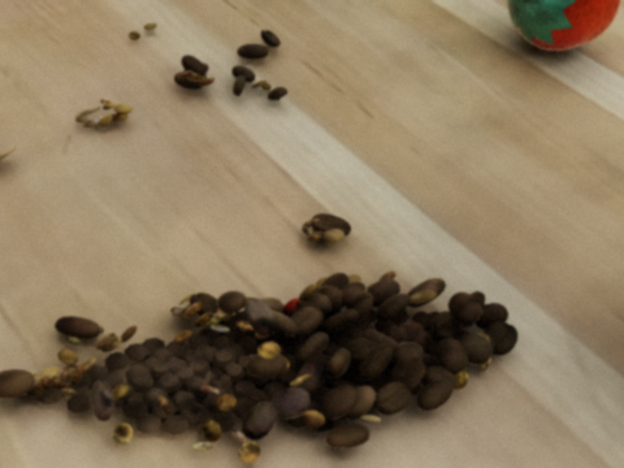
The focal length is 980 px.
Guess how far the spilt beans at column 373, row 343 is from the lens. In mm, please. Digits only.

247

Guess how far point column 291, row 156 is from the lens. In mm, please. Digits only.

329

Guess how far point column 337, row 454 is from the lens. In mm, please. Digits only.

234

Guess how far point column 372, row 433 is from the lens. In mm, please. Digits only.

240

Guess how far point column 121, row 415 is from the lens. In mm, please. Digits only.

236

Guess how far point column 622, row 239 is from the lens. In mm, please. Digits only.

312

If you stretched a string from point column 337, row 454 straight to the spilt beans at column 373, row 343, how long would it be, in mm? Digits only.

30

